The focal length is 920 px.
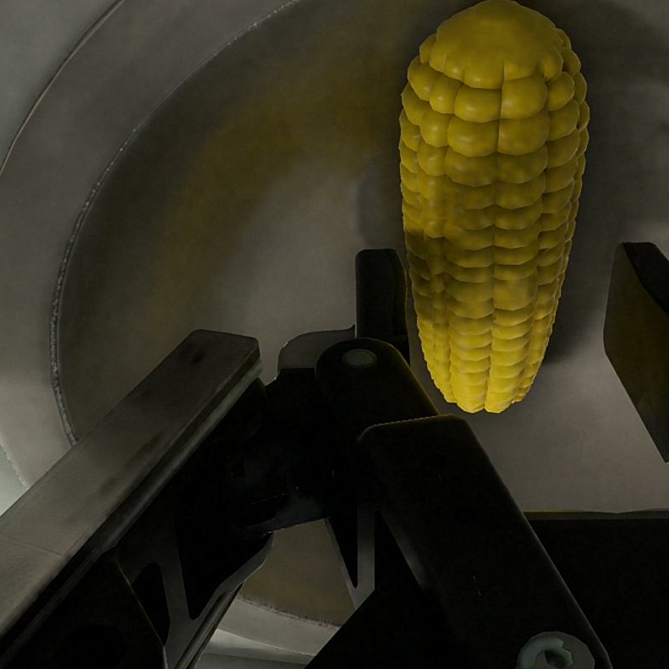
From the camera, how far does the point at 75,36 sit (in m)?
0.106

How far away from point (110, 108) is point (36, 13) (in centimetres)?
1.3

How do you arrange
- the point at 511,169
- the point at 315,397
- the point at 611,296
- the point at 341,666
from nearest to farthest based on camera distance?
the point at 341,666
the point at 315,397
the point at 511,169
the point at 611,296

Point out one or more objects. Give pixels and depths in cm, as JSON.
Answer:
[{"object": "yellow corn cob", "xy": [485, 105], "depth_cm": 13.8}]

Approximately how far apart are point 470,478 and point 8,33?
0.072 meters

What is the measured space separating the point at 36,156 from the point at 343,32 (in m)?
0.059

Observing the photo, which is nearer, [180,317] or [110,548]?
[110,548]

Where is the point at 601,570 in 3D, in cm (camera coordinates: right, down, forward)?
(2.6, 2.3, 8.9)

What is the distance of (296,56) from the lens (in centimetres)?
15.1

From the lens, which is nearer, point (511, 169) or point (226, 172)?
point (511, 169)

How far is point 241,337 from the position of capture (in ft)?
0.389

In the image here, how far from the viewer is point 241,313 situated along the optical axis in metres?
0.188

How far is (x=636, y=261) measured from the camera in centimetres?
15.3

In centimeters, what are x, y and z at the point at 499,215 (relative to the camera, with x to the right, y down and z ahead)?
(2.7, -1.9, 15.0)

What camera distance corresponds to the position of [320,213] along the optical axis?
0.611ft

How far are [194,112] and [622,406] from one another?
4.50 inches

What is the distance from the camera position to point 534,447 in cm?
20.8

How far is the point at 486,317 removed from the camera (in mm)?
168
